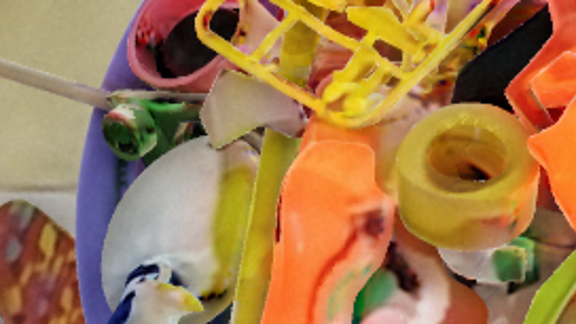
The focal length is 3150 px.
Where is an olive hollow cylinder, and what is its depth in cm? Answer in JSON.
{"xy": [450, 189], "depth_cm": 105.1}
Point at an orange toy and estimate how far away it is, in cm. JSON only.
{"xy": [322, 200], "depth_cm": 108.0}
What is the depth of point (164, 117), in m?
1.15
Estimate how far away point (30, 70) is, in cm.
118.7
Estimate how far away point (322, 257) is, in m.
1.08
